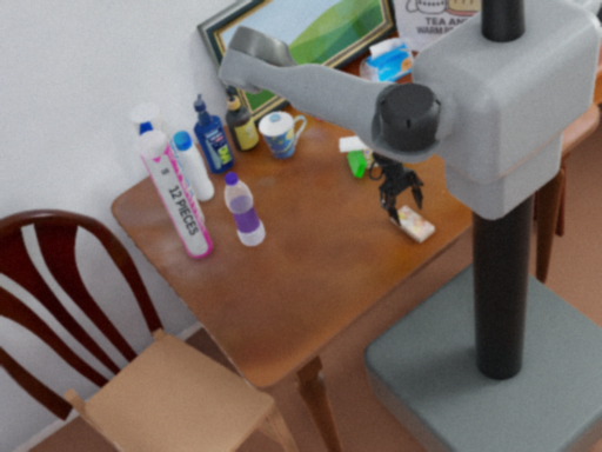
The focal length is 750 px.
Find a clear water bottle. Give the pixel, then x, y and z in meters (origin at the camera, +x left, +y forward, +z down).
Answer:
(242,206), at (0.138, 1.773, -0.046)

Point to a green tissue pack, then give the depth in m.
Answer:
(355,166), 1.963 m

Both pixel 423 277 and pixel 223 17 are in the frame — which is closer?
pixel 223 17

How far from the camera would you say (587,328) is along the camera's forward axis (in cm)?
211.8

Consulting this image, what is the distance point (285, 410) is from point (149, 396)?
524 millimetres

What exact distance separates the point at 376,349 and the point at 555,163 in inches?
36.08

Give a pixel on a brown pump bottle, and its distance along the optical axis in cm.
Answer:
(248, 140), 207.9 cm

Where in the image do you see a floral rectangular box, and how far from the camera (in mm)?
[405, 215], 1837 mm

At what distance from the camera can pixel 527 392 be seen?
2033 mm

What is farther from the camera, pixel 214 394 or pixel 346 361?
pixel 346 361

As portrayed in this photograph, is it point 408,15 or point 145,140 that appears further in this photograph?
point 408,15

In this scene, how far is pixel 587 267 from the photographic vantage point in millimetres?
2539

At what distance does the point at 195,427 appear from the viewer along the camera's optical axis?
77.94 inches

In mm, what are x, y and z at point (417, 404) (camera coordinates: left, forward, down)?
(-323, 2071, 492)

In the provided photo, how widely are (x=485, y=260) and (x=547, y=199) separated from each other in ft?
1.994

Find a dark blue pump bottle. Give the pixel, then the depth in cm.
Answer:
(218,164), 204.5 cm

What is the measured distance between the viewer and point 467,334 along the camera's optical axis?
217.8 cm

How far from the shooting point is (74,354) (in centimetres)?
203.6

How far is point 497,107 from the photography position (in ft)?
3.943

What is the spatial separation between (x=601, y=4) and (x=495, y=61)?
27.6 centimetres

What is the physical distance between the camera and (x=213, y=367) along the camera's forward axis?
208.3 cm

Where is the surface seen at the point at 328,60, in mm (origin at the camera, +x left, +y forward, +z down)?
(-82, 2236, -493)
